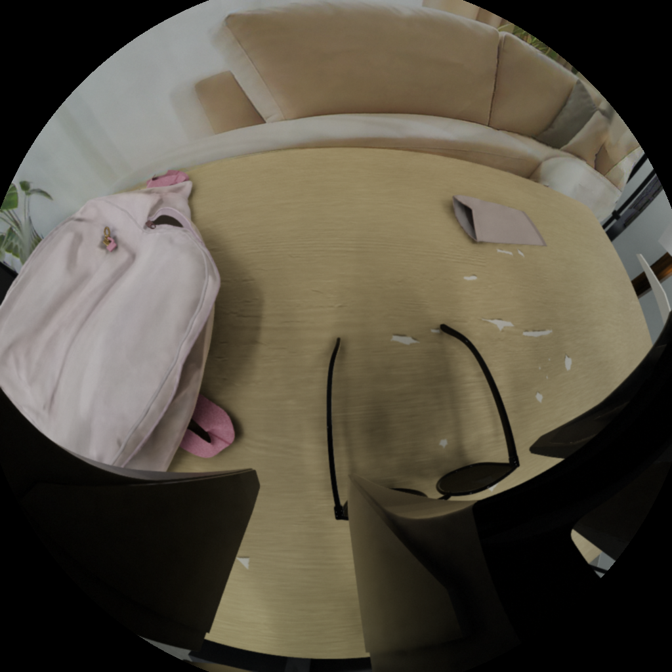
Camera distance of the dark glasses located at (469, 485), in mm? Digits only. 148
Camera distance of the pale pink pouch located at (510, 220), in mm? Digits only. 287
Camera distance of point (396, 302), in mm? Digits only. 245
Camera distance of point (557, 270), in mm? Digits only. 269
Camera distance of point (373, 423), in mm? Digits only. 204
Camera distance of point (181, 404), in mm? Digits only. 160
